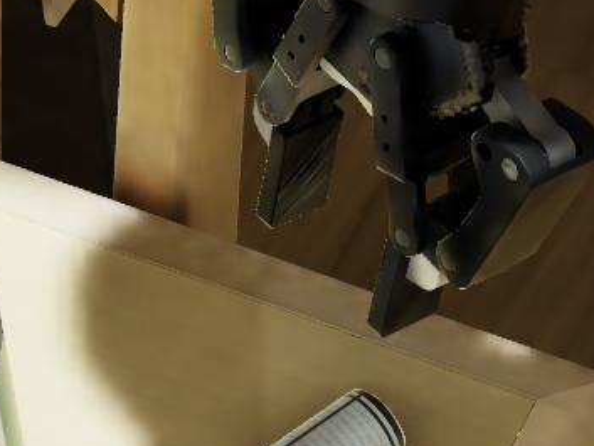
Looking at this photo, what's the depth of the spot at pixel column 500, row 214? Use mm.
It's roughly 923 millimeters from the lens.

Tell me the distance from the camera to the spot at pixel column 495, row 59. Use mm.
Roughly 923 millimeters from the viewpoint.

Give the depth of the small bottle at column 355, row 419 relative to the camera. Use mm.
1057 millimeters.

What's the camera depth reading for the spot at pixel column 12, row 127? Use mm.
The depth is 1612 millimeters.

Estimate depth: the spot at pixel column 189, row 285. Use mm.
Its depth is about 1124 millimeters.

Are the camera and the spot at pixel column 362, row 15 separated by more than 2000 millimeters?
no

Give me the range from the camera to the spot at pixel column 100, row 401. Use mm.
Roughly 1096 millimeters.

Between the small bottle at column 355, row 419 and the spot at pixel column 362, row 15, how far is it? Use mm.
That's roughly 161 millimeters.

